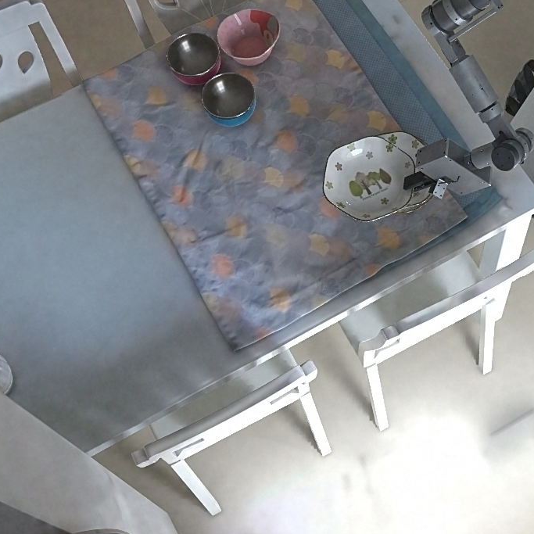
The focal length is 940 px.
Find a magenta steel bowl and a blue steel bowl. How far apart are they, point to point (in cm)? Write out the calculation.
Magenta steel bowl: pixel (184, 59), depth ≈ 224.3 cm
Blue steel bowl: pixel (236, 106), depth ≈ 220.1 cm
Offset across the image ≈ 17.9 cm
Depth offset = 224.3 - 220.1 = 4.2 cm
Straight-line distance = √(offset across the image² + depth offset²) = √(17.9² + 4.2²) = 18.4 cm
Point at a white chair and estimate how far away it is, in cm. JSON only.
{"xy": [392, 318], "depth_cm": 234.3}
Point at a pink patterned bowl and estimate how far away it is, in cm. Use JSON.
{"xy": [243, 43], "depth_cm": 226.9}
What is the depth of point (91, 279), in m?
2.056
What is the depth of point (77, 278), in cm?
205.7
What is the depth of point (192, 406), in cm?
226.6
